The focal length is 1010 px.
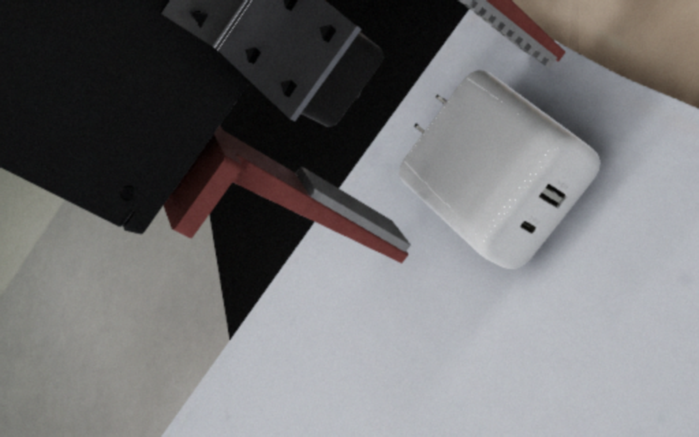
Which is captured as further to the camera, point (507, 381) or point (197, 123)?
point (507, 381)

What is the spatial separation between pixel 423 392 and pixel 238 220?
59.3 centimetres

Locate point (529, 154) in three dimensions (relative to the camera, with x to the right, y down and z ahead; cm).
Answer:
(5.5, -2.0, 31.1)

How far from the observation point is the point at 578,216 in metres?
0.328

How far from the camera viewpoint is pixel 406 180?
0.343 meters

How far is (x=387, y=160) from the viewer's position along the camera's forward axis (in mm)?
389

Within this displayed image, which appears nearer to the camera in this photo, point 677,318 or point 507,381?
point 677,318

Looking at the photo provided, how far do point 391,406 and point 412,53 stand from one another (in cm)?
53.4

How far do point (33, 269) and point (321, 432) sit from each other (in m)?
1.432

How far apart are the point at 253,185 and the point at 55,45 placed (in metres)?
0.073

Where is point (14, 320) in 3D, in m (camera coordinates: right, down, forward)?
(-0.562, 0.171, 1.692)

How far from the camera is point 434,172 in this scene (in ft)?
1.092

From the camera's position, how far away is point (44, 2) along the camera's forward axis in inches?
9.58

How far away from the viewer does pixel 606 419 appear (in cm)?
30.1

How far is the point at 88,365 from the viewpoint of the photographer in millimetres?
1527

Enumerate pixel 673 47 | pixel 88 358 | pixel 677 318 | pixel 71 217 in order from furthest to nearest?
pixel 71 217 > pixel 88 358 > pixel 673 47 > pixel 677 318

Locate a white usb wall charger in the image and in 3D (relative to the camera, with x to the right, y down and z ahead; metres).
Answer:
(470, 178), at (0.039, -0.013, 0.323)

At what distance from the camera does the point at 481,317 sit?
0.340m
